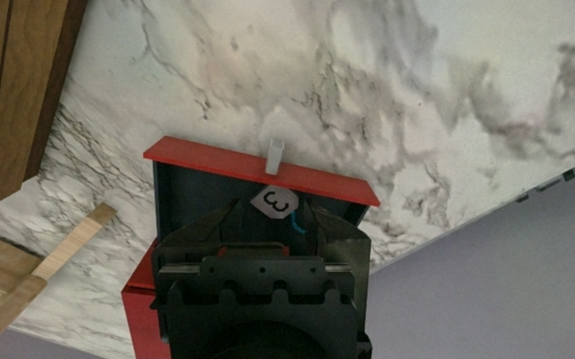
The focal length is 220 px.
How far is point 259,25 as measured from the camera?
0.135 meters

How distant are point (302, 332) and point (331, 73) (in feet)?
0.491

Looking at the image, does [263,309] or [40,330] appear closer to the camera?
[263,309]

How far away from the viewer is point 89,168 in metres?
0.183

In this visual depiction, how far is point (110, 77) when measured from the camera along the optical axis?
5.79 inches

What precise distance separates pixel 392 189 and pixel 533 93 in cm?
11.5

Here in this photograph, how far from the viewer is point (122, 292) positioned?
151 mm

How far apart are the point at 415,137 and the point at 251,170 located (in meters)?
0.132

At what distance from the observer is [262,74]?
0.492ft

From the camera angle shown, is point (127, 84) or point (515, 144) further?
point (515, 144)

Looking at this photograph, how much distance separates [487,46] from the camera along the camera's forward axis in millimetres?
146

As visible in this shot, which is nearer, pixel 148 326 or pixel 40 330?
pixel 148 326

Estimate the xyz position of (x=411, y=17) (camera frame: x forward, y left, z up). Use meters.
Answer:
(0.137, -0.075, 0.099)

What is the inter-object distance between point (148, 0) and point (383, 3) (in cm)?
13.9

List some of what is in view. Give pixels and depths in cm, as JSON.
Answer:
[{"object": "tag", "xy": [269, 202], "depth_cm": 18.9}, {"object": "wooden rack", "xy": [20, 279], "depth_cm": 21.5}]

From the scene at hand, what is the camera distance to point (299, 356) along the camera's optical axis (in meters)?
0.074

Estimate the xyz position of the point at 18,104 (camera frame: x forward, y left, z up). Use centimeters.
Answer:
(12.0, 15.4, 4.3)

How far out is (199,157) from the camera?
151 millimetres
